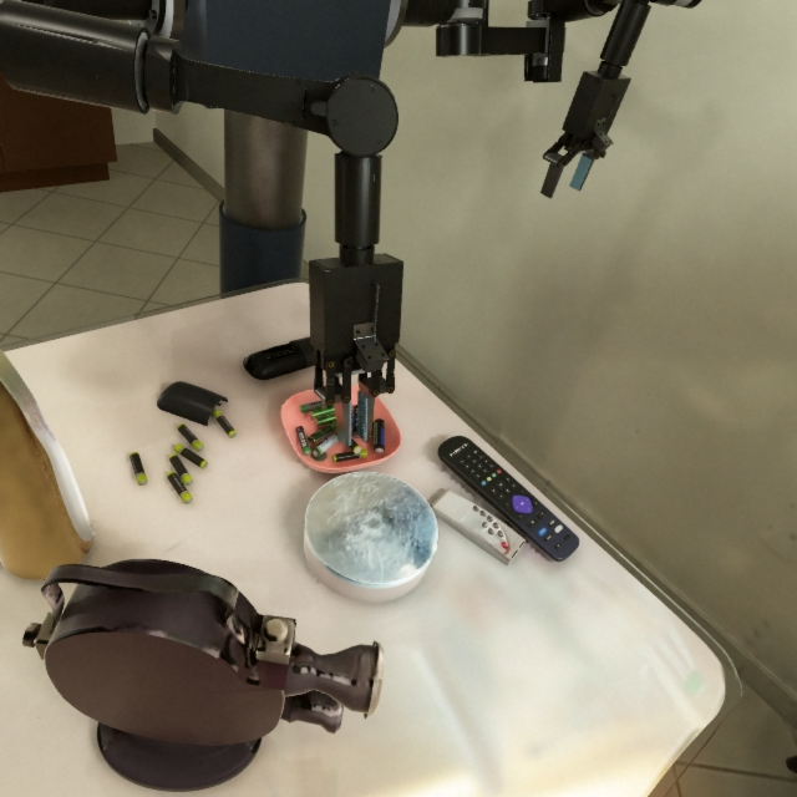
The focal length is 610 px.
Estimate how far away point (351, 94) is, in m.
0.487
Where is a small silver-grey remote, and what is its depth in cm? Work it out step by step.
Location: (476, 529)
Edge pixels: (438, 496), (516, 552)
Span in the image = sqrt((516 - 438)**2 + (552 - 496)**2) = 96 px
True span ~ 10.8 cm
Depth = focal length * true span / span in the image = 610 * 10.8 / 96 = 68.6 cm
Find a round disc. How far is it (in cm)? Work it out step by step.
Location: (372, 531)
Edge pixels: (303, 537), (438, 537)
Span in the image = 438 - 303 = 135 px
True span ~ 13.9 cm
Depth = focal length * true span / span in the image = 610 * 13.9 / 135 = 62.8 cm
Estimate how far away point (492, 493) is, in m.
0.718
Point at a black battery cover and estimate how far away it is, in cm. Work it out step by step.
Location: (181, 399)
Edge pixels: (161, 391), (212, 410)
Span in the image = sqrt((212 - 161)**2 + (410 - 391)**2) = 54 px
True span ~ 7.1 cm
Depth = focal length * true span / span in the image = 610 * 7.1 / 54 = 80.2 cm
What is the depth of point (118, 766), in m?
0.461
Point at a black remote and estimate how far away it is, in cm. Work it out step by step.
Location: (522, 501)
Edge pixels: (444, 441), (571, 554)
Span in the image = sqrt((571 - 444)**2 + (554 - 441)**2) = 170 px
True span ~ 19.9 cm
Depth = focal length * true span / span in the image = 610 * 19.9 / 170 = 71.4 cm
